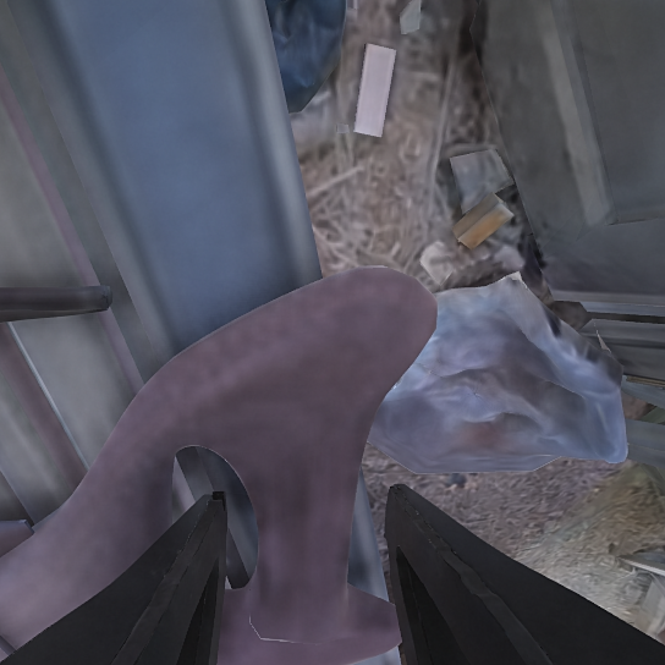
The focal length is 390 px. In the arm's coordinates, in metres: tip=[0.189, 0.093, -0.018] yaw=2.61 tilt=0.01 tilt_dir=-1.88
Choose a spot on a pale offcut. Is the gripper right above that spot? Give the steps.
Pale offcut: pixel (373, 119)
Where the gripper would land: (304, 487)
Gap right in the image: about 0.083 m
Gap up in the image: about 0.139 m
Image right, in the arm's axes = (cos(yaw), sin(yaw)) = (cos(2.61), sin(2.61)) = (-0.862, 0.507)
Image up, in the arm's axes = (-sin(yaw), cos(yaw)) = (-0.507, -0.862)
Move = gap right * image right + gap up * image up = 0.083 * (-0.862, 0.507) + 0.139 * (-0.507, -0.862) = (-0.142, -0.078) m
Goal = tip + move = (0.189, 0.093) + (-0.142, -0.078) = (0.047, 0.015) m
Distance to move = sqrt((-0.142)^2 + (-0.078)^2) = 0.162 m
Lined up (within 0.02 m)? 0.162 >= 0.02, so no
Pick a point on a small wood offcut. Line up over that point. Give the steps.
Small wood offcut: pixel (474, 226)
Where the gripper would land: (304, 487)
Gap right in the image: about 0.189 m
Gap up in the image: about 0.039 m
Image right, in the arm's axes = (cos(yaw), sin(yaw)) = (cos(2.61), sin(2.61)) = (-0.862, 0.507)
Image up, in the arm's axes = (-sin(yaw), cos(yaw)) = (-0.507, -0.862)
Move = gap right * image right + gap up * image up = 0.189 * (-0.862, 0.507) + 0.039 * (-0.507, -0.862) = (-0.183, 0.062) m
Goal = tip + move = (0.189, 0.093) + (-0.183, 0.062) = (0.006, 0.155) m
Distance to move = sqrt((-0.183)^2 + 0.062^2) = 0.193 m
Lined up to begin with (within 0.02 m)? 0.193 >= 0.02, so no
